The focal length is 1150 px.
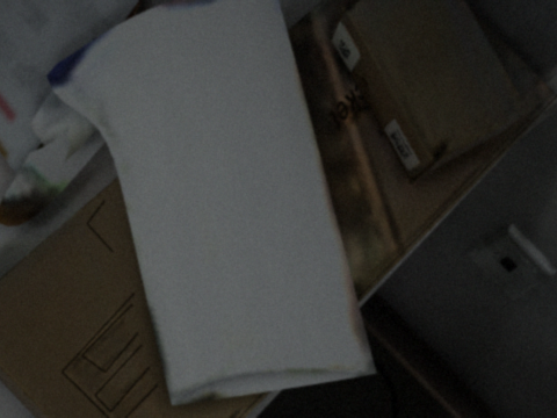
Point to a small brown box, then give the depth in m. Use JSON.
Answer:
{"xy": [456, 73], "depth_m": 0.823}

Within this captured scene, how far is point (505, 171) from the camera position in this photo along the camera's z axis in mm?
1137

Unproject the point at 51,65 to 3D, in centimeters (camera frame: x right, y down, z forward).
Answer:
(-17.2, -10.9, 86.5)

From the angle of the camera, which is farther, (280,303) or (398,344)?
(398,344)

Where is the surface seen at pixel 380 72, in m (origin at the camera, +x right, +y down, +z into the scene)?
(0.072, -0.096, 0.811)

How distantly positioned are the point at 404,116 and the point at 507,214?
0.418 meters

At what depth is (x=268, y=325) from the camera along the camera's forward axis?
0.771 metres

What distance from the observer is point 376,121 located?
0.855 m

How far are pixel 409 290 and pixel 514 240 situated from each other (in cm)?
32.8

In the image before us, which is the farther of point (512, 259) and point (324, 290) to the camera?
point (512, 259)

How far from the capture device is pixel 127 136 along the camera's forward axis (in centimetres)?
80.4

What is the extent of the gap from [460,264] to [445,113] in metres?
0.562

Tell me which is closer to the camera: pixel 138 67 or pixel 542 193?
pixel 138 67

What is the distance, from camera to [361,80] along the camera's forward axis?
2.779 ft

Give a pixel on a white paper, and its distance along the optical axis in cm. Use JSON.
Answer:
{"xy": [203, 135], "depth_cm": 80.2}

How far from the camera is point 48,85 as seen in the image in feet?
2.823

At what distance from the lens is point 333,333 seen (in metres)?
0.781

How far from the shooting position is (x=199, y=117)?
0.805m

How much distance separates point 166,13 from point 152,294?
0.670 feet
